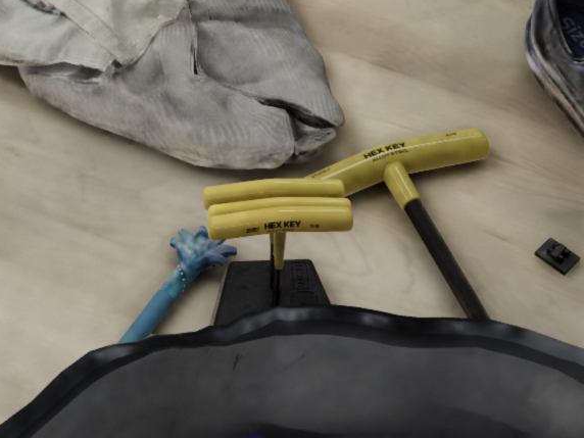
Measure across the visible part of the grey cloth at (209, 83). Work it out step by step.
Actual size ≈ 19.9 cm
Opposite edges: (25, 83), (328, 83)
Apparent size = 328 - 25 = 303 px
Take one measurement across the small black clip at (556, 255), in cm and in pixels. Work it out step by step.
Actual size ≈ 2.3 cm
Opposite edges: (542, 245), (572, 267)
Apparent size = sqrt((572 - 542)^2 + (267 - 245)^2) = 37 px
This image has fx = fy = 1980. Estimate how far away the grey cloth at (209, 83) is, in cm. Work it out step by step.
Distance = focal length * actual size / apparent size = 1980 * 19.9 / 303 = 130.0 cm
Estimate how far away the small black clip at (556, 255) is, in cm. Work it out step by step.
Distance = focal length * actual size / apparent size = 1980 * 2.3 / 37 = 123.1 cm
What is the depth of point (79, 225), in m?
1.240
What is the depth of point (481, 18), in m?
1.355
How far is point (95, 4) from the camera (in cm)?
132.2
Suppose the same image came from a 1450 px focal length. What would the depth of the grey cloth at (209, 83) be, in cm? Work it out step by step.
Distance = focal length * actual size / apparent size = 1450 * 19.9 / 303 = 95.2 cm
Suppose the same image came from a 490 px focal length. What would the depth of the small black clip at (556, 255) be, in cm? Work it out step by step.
Distance = focal length * actual size / apparent size = 490 * 2.3 / 37 = 30.5 cm
